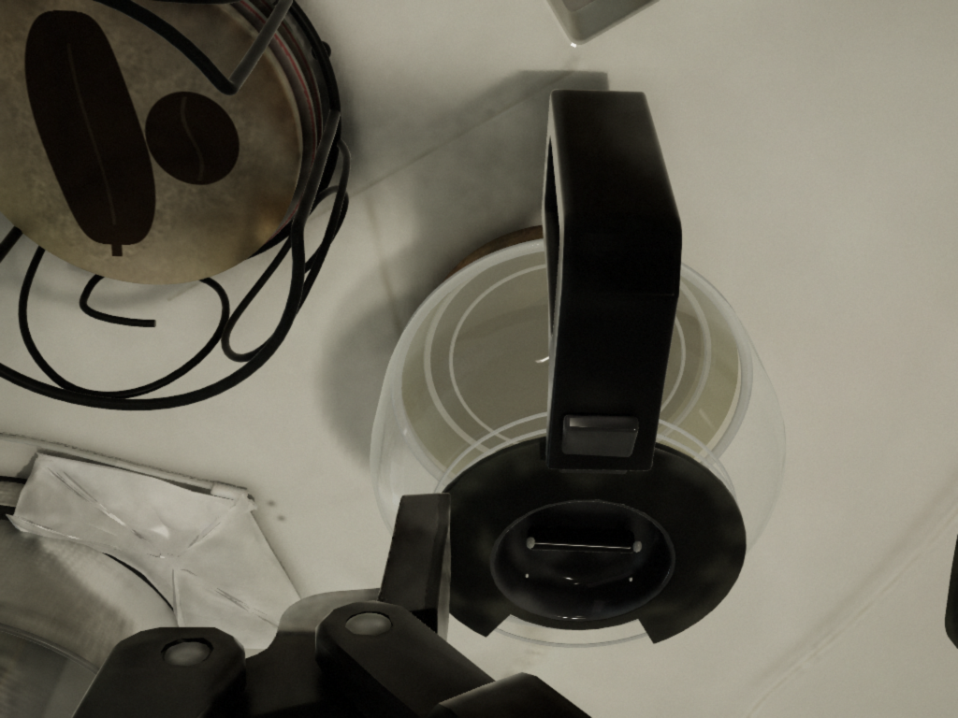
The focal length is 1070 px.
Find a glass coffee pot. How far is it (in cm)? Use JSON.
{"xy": [647, 434], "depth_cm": 26.8}
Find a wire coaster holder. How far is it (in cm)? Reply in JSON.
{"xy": [322, 49], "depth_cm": 31.6}
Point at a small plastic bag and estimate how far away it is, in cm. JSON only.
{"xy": [70, 503], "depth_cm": 41.7}
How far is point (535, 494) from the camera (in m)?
0.284
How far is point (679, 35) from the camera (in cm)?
32.3
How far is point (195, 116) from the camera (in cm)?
30.8
